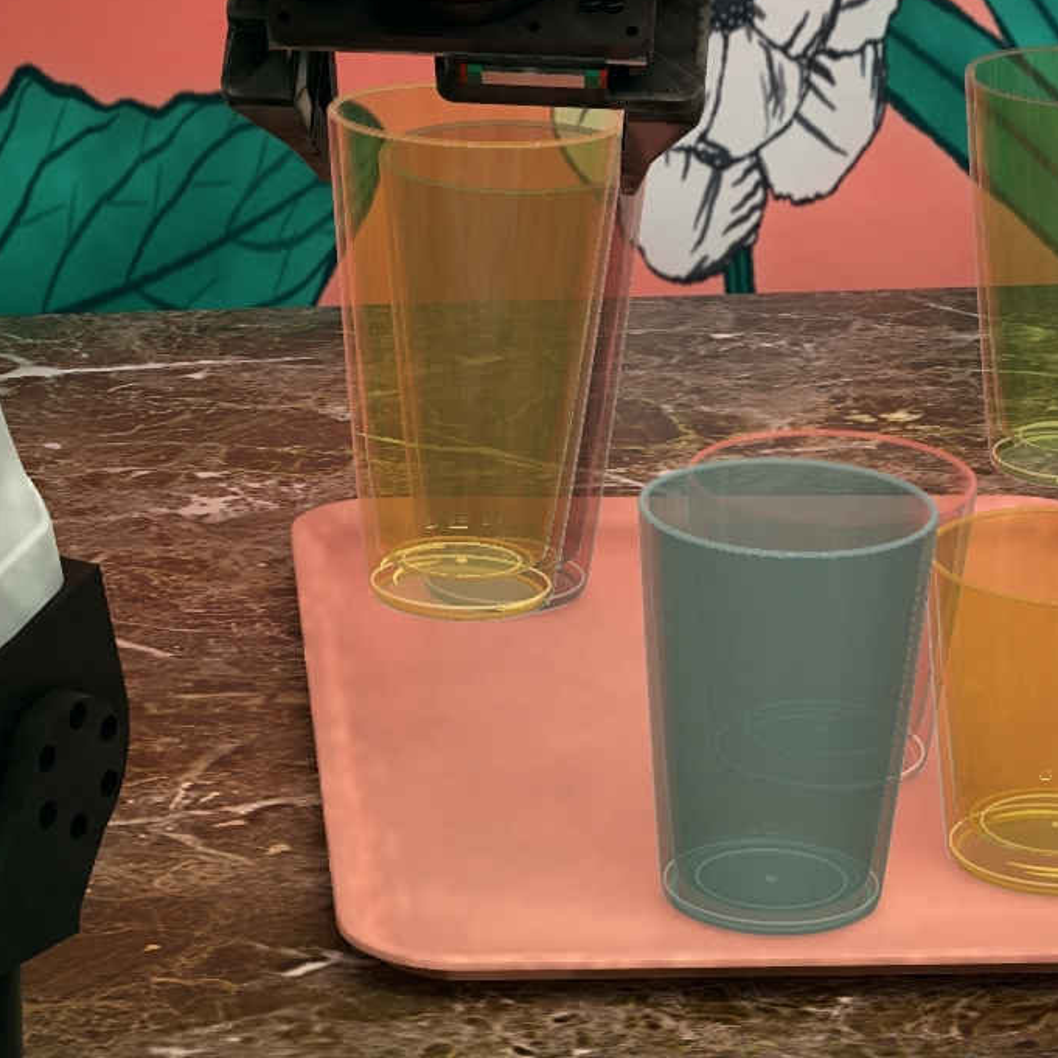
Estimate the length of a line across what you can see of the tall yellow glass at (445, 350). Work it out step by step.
Actual size: about 6.9 cm
Endpoints: (344, 344), (593, 361)
Size in the image = sqrt((593 - 344)^2 + (361 - 344)^2) = 250 px
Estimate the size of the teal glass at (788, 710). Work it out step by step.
Actual size: about 13.3 cm
Endpoints: (788, 458), (788, 936)
Size in the image = 936 - 458 = 478 px
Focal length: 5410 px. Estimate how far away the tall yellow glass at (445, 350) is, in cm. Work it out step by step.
Distance = focal length * actual size / size in the image = 5410 * 6.9 / 250 = 149.3 cm
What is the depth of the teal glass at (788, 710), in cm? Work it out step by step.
Distance = focal length * actual size / size in the image = 5410 * 13.3 / 478 = 150.5 cm
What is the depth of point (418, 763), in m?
1.572
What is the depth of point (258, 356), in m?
1.956
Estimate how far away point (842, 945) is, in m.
1.455
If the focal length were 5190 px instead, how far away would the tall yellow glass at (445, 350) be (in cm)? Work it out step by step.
Distance = focal length * actual size / size in the image = 5190 * 6.9 / 250 = 143.2 cm
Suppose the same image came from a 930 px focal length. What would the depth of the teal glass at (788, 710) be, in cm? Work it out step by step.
Distance = focal length * actual size / size in the image = 930 * 13.3 / 478 = 25.9 cm
